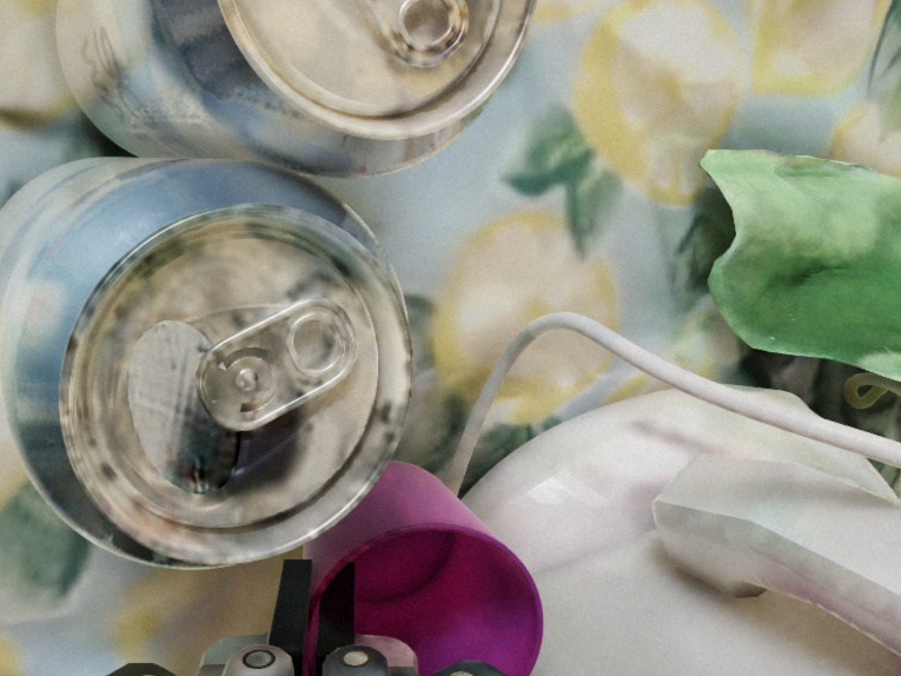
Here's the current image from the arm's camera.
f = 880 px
Prompt: What about the green cloth located at column 841, row 229, within 500 mm of the jaw tips?
Response: Yes

